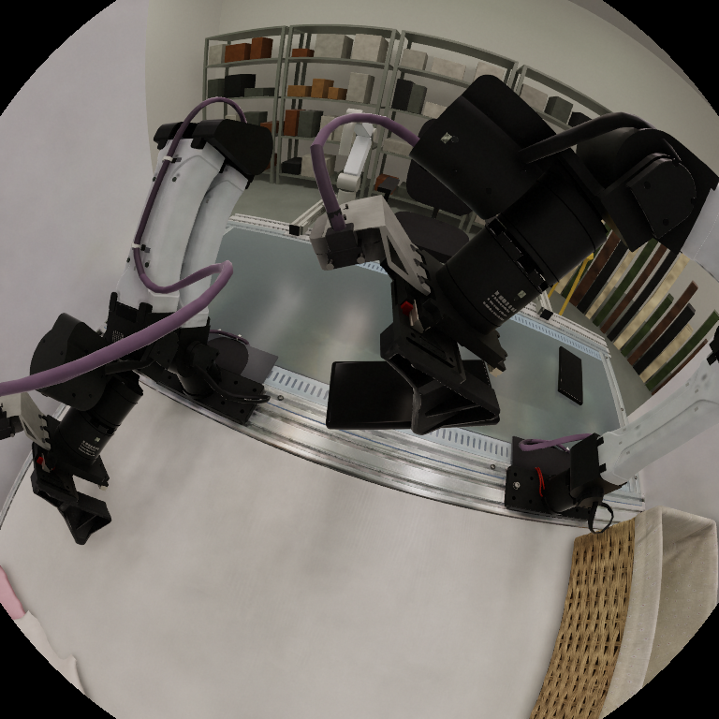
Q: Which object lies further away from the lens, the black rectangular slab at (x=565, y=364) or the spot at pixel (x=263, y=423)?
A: The black rectangular slab at (x=565, y=364).
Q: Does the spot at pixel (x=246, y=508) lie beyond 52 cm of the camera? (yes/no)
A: No.
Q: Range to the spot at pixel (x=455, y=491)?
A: Roughly 39.0 cm.
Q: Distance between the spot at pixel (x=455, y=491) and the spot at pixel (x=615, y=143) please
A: Roughly 43.0 cm.
